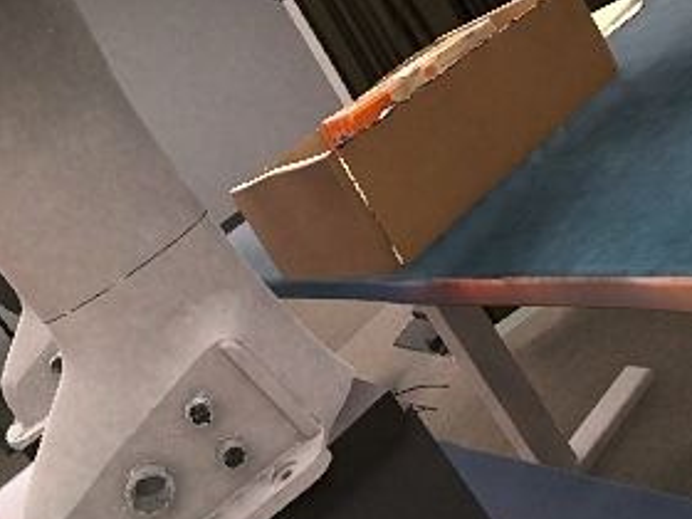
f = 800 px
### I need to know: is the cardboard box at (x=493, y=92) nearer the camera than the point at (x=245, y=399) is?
no

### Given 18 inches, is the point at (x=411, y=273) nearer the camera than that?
no

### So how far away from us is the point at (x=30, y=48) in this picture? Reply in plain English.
Maybe 15.6 inches.

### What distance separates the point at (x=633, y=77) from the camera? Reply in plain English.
That's 31.3 inches.

